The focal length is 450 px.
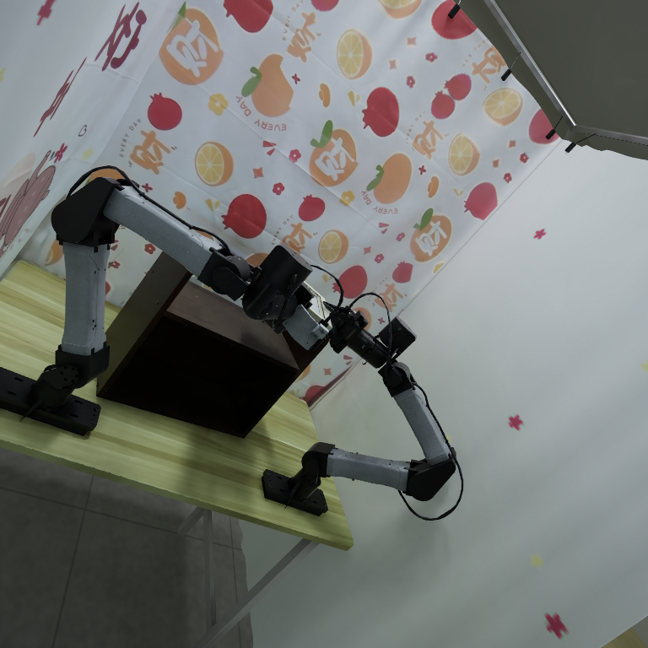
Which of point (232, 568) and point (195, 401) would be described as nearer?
point (195, 401)

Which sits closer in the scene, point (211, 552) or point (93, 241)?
point (93, 241)

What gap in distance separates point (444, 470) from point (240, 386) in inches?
24.53

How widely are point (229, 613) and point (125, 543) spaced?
0.517 m

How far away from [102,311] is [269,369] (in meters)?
0.528

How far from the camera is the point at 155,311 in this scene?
3.011 ft

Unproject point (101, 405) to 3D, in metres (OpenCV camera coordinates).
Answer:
(-0.480, 0.176, 0.962)

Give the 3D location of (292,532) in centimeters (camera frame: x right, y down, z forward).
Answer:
(-7.6, 50.3, 107.4)

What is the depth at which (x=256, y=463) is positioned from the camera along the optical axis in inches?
46.04

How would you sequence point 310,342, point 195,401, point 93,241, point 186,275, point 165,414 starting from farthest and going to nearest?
point 195,401, point 165,414, point 186,275, point 310,342, point 93,241

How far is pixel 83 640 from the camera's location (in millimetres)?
1271

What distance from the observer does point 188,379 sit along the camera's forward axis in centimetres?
123.7

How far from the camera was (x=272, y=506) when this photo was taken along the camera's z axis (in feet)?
3.544

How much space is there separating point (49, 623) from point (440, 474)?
3.851 feet

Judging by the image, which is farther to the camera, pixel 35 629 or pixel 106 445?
pixel 35 629

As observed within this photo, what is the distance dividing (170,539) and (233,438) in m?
0.824

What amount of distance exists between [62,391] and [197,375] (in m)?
0.480

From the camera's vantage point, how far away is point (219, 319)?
41.65 inches

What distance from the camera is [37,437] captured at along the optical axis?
799 mm

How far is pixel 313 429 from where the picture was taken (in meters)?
1.537

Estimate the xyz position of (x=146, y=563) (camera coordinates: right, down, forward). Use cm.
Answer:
(-62.8, 84.6, 157.8)

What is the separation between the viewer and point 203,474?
1.008 meters

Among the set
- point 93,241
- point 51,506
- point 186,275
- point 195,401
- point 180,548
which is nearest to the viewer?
point 93,241
